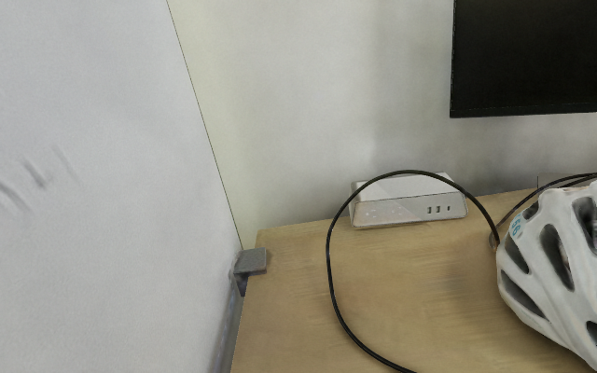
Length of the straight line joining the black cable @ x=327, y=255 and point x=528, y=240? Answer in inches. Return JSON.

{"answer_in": 8.9}

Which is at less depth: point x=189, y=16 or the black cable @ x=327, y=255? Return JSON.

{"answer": "black cable @ x=327, y=255"}

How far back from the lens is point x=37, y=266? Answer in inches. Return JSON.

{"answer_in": 6.8}

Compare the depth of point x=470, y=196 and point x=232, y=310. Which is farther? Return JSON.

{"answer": "point x=232, y=310"}

